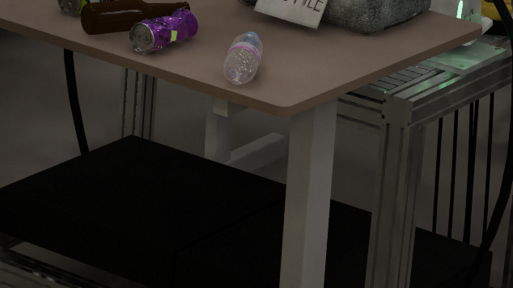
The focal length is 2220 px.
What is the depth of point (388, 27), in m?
3.842
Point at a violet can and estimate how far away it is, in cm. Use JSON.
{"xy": [150, 30], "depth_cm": 363.1}
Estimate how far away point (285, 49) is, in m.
3.715
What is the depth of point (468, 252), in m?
4.515
